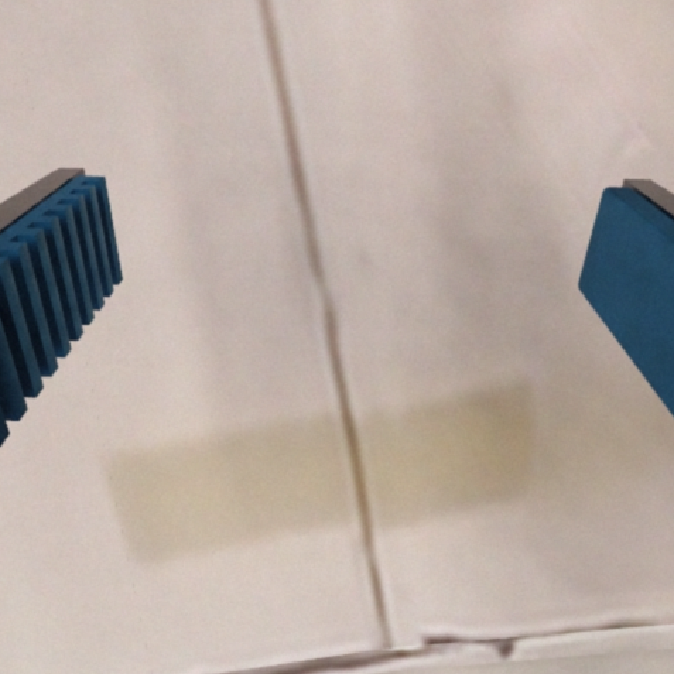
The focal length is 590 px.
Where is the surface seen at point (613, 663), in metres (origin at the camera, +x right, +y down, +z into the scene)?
(0.109, 0.129, 0.241)

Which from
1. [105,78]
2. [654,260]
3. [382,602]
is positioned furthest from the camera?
[382,602]

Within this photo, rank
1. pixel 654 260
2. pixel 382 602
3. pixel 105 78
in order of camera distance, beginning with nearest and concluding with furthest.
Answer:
pixel 654 260 < pixel 105 78 < pixel 382 602

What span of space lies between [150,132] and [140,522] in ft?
0.489

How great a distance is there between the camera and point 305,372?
223 mm

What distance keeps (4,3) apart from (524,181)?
0.196 meters

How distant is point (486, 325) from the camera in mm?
220

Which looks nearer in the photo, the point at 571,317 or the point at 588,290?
the point at 588,290

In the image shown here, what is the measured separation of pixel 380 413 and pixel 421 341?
31 mm

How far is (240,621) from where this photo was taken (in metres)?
0.236

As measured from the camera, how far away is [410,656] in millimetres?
239

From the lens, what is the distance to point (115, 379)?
22.4cm

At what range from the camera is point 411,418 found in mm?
225

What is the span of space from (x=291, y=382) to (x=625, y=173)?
0.139 metres

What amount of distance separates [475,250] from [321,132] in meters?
0.070

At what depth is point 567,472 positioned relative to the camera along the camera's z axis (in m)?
0.227

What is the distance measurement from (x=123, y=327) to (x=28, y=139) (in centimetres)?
7.6

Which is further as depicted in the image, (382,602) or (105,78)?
(382,602)

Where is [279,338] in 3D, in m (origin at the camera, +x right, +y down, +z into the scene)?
(-0.022, 0.001, 0.221)

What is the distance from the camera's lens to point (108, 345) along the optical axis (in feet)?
0.729

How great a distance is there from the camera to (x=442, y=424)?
8.85 inches

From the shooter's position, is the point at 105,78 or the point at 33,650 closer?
the point at 105,78

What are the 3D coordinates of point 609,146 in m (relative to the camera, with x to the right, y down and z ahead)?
(0.095, -0.066, 0.211)
